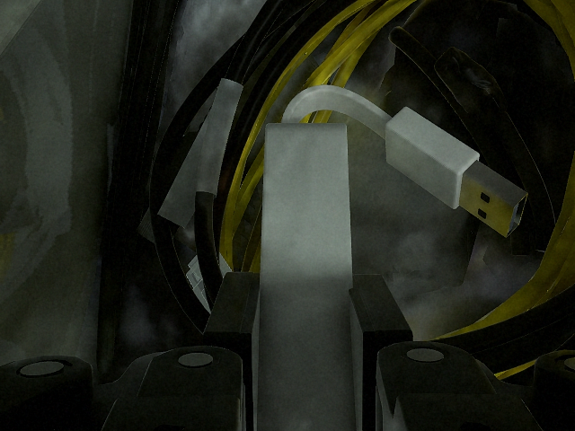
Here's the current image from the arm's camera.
What distance is there between the spot at x=469, y=359 and the spot at x=222, y=11, in cm? Write numbers in words.
Answer:
nineteen centimetres
How much larger is the depth of the spot at x=222, y=11 than that of the black coiled cable at x=180, y=163, in cm? Write numbers in words.
Answer:
four centimetres
Depth of the spot at x=396, y=247 from the viewer, in cm? Write numbers in words.
Answer:
twenty-one centimetres
Estimate how far from the lens the spot at x=226, y=357 is. In cm, please. Write numbers in words.
Answer:
nine centimetres
what's the real distance the spot at x=450, y=418 to the black coiled cable at x=180, y=163
In cm, please. Write numbers in words.
Answer:
sixteen centimetres
Depth estimate for the spot at x=450, y=418, please. In cm, please. Write numbers in words.
Answer:
six centimetres
